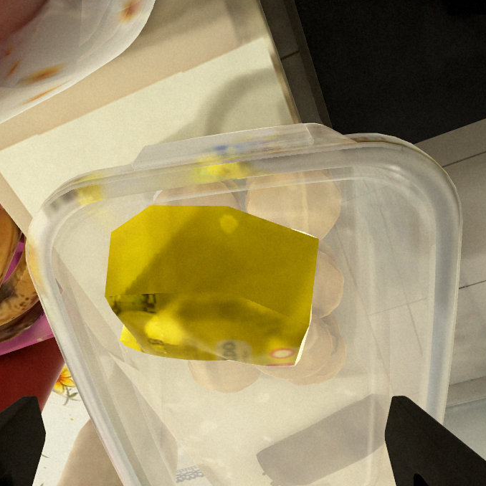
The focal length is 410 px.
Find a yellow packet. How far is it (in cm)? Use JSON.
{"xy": [235, 255], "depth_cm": 10.8}
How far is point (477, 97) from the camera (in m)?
0.834
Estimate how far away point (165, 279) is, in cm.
10.4
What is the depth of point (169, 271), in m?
0.105
